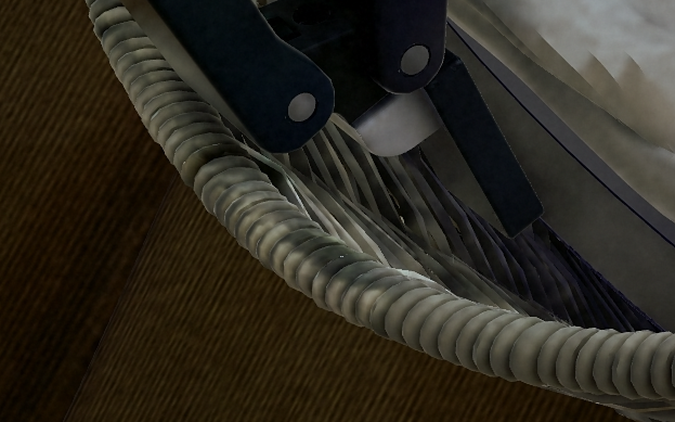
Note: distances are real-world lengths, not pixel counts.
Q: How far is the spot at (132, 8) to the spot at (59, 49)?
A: 51.4 cm
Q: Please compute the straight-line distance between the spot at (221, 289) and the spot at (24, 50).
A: 13.6 cm
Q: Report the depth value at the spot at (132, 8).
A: 46.3 cm
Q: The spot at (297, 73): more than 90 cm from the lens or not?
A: no
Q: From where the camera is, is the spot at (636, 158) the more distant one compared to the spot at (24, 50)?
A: no
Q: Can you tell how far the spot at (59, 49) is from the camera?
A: 97.4 cm
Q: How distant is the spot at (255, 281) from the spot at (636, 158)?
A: 39.9 cm
